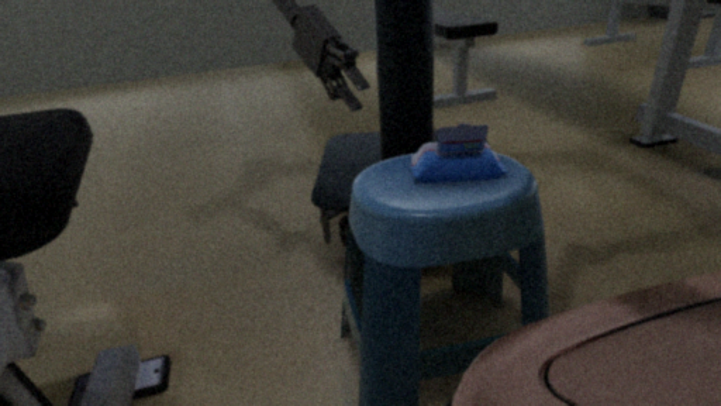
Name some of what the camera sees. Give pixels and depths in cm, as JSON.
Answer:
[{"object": "blue plastic stool", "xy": [409, 217], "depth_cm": 72.1}]

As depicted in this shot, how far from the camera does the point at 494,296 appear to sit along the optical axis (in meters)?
1.177

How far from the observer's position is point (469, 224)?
72.2cm

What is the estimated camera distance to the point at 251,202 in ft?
5.713

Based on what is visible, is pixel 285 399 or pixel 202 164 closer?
pixel 285 399

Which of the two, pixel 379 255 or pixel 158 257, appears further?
pixel 158 257

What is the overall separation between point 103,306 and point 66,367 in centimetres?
21.1

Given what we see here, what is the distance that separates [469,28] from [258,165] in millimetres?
1263

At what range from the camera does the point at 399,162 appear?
898 millimetres

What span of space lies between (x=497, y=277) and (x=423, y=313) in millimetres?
208

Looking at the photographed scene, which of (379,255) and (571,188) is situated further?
(571,188)

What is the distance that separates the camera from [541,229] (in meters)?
0.794

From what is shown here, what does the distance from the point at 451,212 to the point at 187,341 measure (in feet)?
2.541

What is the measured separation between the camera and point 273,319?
46.23 inches

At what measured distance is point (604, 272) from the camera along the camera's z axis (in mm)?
1246

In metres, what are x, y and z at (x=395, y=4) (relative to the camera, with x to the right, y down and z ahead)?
(0.083, -0.474, 1.088)

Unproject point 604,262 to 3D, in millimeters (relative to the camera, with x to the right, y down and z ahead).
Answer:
(691, 169, 1283)

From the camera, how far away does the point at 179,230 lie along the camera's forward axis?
1594 millimetres
